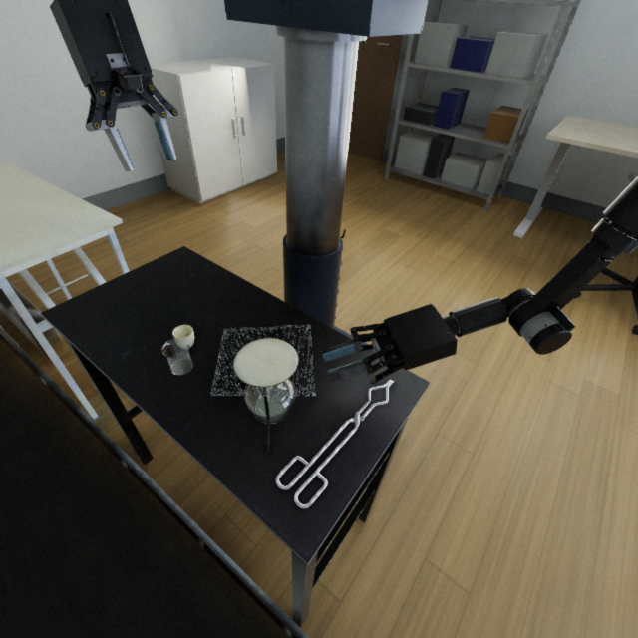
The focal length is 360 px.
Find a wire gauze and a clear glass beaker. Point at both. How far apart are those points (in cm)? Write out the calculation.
Wire gauze: at (272, 356), depth ≈ 57.9 cm
Clear glass beaker: at (178, 346), depth ≈ 72.4 cm
Gap in the image plane ≈ 21.0 cm
Depth gap = 72.4 − 57.9 = 14.5 cm
Distance = √(gap in the image plane² + depth gap²) = √(21.0² + 14.5²) = 25.5 cm
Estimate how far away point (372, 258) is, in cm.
245.1
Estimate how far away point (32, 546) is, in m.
1.121
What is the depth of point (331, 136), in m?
0.699
